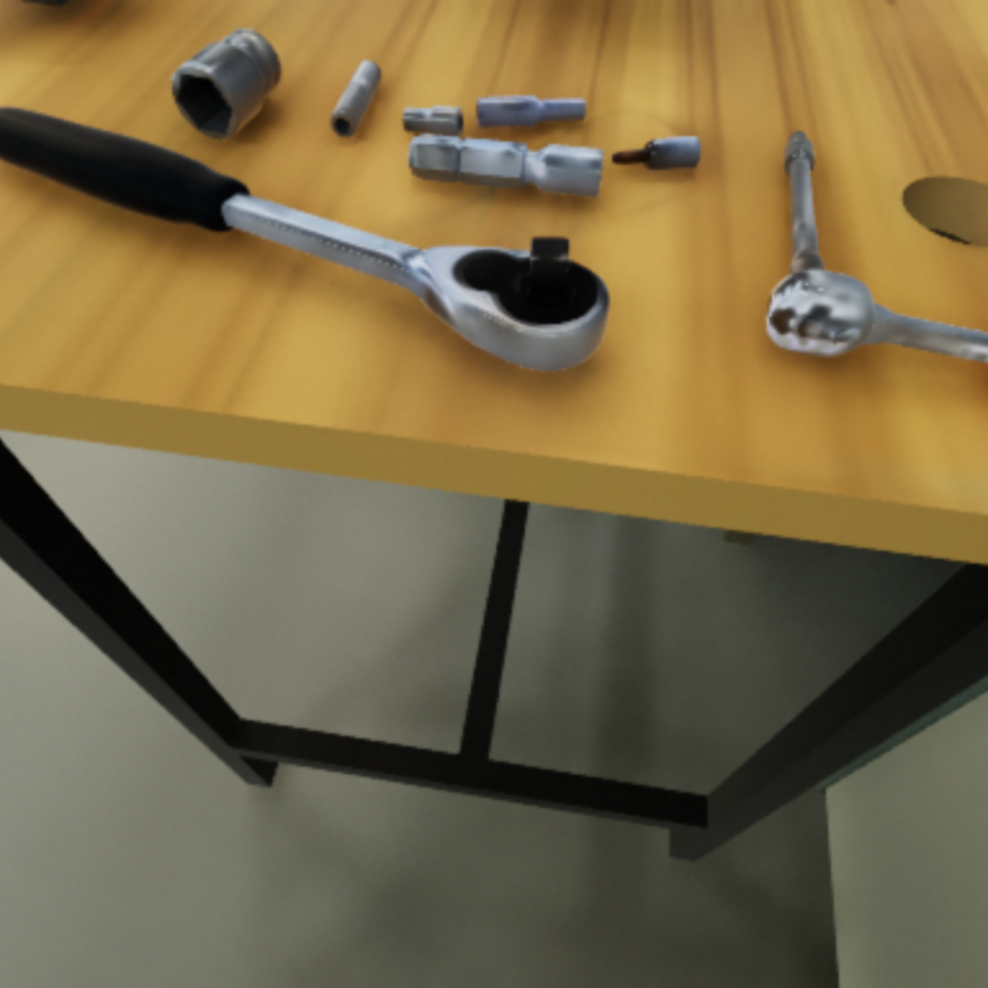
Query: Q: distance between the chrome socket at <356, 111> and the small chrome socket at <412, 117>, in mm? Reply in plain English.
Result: I'd say 25 millimeters.
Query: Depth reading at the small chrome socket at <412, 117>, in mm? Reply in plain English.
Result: The small chrome socket at <412, 117> sits about 312 millimeters away.
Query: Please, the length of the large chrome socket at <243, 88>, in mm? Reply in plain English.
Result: Somewhere around 51 millimeters.
